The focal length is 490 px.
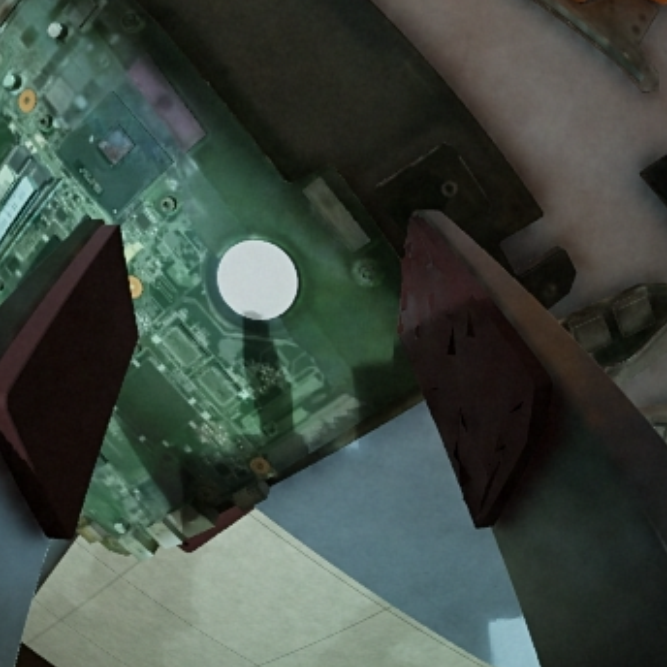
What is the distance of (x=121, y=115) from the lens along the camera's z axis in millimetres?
149

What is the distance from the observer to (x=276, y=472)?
198 mm

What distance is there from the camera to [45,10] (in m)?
0.135

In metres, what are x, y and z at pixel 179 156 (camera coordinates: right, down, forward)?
(-0.052, -0.061, 0.154)

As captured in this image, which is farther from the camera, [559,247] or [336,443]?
[336,443]

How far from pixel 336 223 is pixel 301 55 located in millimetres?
57

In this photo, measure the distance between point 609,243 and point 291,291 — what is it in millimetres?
120

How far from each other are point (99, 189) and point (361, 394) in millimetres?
123

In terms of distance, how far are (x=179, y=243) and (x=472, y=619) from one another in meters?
0.249

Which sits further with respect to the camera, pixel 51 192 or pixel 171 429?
pixel 171 429

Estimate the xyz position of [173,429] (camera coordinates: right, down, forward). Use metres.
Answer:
(-0.066, 0.041, 0.196)

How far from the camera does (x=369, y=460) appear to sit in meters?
0.206

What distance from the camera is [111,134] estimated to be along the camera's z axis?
0.496 ft

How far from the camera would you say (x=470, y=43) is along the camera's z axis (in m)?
0.143

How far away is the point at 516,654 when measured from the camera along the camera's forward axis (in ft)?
0.834

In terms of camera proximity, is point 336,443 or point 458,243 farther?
point 336,443

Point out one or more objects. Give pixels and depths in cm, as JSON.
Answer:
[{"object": "flat triangular bracket", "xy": [615, 24], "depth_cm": 13.1}]

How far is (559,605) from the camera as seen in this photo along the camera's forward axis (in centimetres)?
3.6
